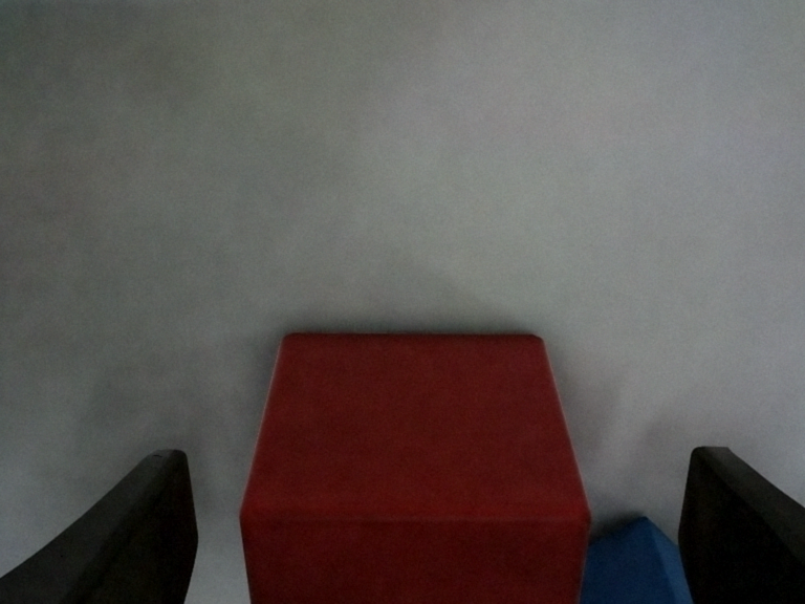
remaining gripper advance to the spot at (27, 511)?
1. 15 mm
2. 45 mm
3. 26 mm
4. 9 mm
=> 3
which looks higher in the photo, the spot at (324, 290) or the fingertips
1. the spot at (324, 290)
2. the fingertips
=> 1
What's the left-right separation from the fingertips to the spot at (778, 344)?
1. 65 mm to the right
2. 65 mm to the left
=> 1
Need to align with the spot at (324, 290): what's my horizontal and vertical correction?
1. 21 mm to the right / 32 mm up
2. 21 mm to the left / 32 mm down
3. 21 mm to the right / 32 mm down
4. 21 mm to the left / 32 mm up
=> 4
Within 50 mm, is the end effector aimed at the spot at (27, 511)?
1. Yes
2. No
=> 2
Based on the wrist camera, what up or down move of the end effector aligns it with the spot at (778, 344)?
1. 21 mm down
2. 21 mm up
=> 2
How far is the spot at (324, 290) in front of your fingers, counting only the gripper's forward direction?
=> 20 mm.
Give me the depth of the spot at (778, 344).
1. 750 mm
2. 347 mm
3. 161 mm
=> 3
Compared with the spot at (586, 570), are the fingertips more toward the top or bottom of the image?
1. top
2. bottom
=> 1
